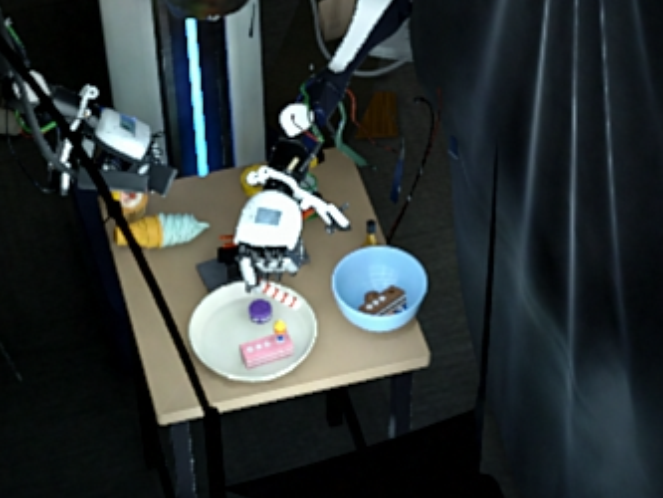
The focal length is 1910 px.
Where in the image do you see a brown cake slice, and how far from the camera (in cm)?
[383, 297], 300.7 cm

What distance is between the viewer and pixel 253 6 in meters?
3.438

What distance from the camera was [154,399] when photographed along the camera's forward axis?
2928 millimetres

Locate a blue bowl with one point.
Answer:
(349, 293)

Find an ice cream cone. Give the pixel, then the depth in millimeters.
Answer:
(174, 232), 3113 millimeters

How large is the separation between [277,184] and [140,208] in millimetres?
363

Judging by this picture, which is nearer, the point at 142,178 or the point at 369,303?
the point at 142,178

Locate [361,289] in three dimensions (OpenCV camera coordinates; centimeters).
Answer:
(4.8, 6.5, 305.5)

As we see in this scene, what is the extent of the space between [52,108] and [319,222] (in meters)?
1.216

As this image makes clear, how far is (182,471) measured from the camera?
3.061 m

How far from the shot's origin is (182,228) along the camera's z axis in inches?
122.68

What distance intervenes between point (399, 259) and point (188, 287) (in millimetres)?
345

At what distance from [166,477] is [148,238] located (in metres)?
0.596

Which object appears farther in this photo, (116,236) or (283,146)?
(116,236)

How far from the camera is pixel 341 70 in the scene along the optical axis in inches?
116.89

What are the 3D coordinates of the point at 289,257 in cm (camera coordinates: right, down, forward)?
(-6.3, 1.3, 285.7)

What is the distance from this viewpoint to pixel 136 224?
310.7 cm

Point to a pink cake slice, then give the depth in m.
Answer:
(249, 355), 2.940 m

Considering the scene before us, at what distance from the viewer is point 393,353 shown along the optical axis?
2.987m

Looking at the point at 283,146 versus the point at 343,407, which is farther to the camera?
the point at 343,407

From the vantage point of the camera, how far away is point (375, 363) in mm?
2974
